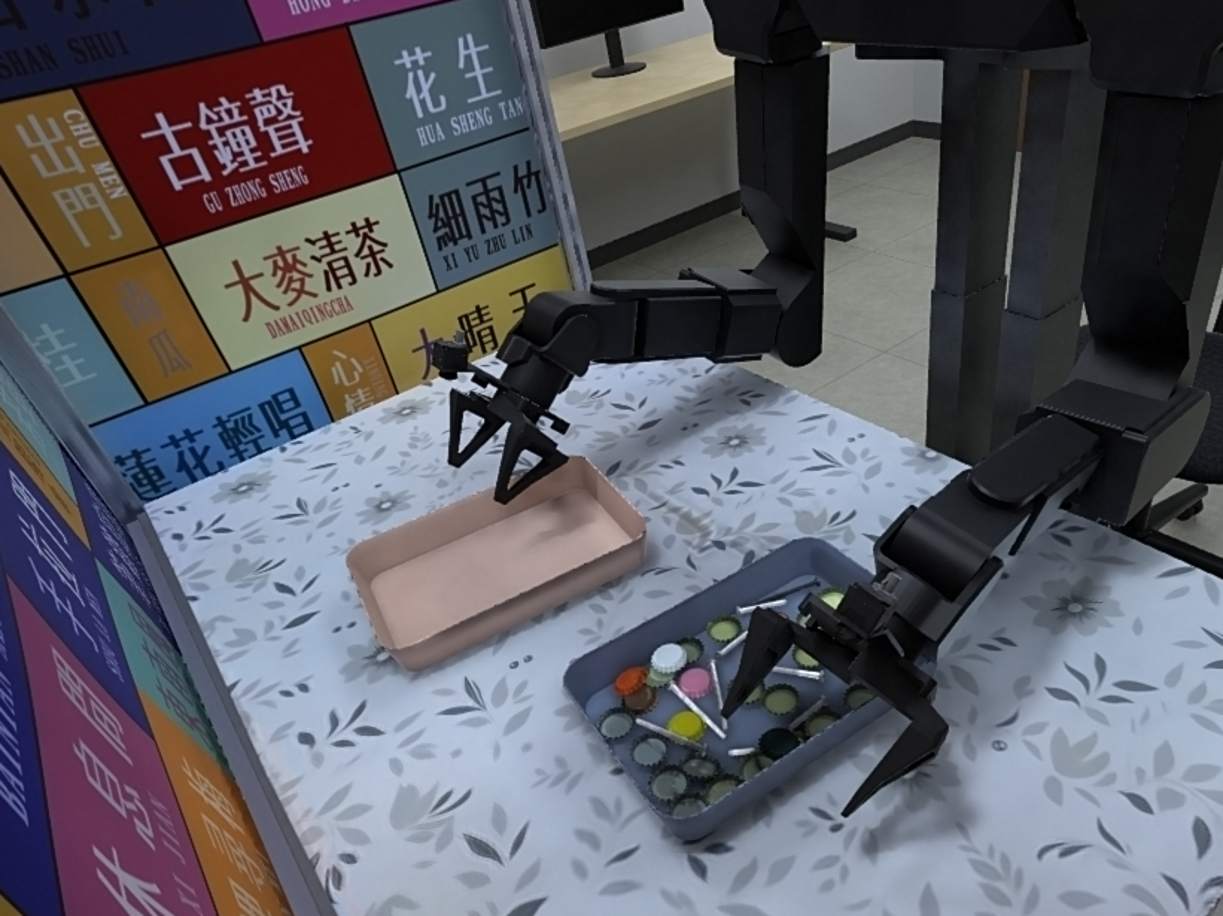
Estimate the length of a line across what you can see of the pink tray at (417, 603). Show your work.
Real size ≈ 27.3 cm
Opposite edges: (367, 617), (624, 497)
Size in the image = √((624 − 367)² + (617 − 497)²) = 284 px
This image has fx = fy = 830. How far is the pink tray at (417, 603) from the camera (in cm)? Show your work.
Distance from the camera = focal length × real size ÷ size in the image = 830 × 27.3 ÷ 284 = 79.8 cm
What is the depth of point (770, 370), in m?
2.648
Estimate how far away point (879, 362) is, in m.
2.589
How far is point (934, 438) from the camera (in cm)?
104.6
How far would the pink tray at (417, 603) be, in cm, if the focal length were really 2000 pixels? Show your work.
Distance from the camera = focal length × real size ÷ size in the image = 2000 × 27.3 ÷ 284 = 192.3 cm
